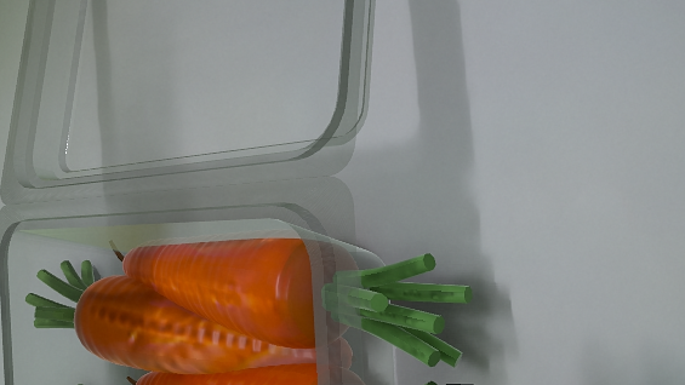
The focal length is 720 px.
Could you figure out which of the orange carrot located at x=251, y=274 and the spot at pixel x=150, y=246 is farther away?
spot at pixel x=150, y=246
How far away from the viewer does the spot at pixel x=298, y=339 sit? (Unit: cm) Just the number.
26.6
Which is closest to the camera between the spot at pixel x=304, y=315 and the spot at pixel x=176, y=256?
spot at pixel x=304, y=315
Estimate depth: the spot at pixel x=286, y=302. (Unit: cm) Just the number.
26.0
